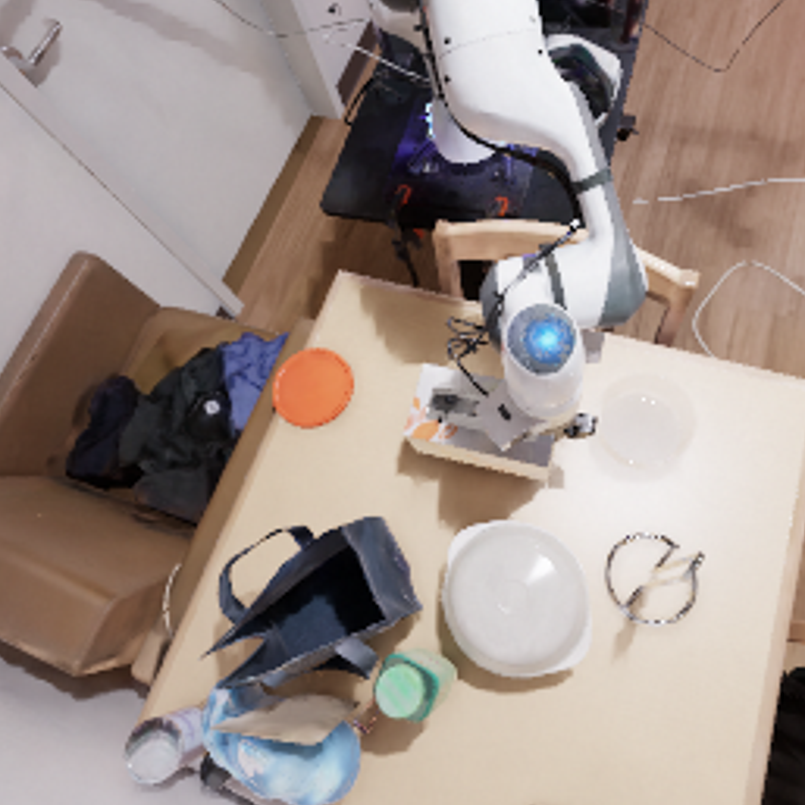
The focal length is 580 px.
Operator: Compared to 10 cm, is the white domed lid at pixel (518, 612) wider? (yes/no)
Robot: yes
Operator: Depth of the white domed lid at pixel (518, 612) from the viewer?
Robot: The camera is 76.9 cm from the white domed lid at pixel (518, 612).
Operator: Give me the depth of the navy tote bag at pixel (352, 590).
Robot: Looks like 95.9 cm.
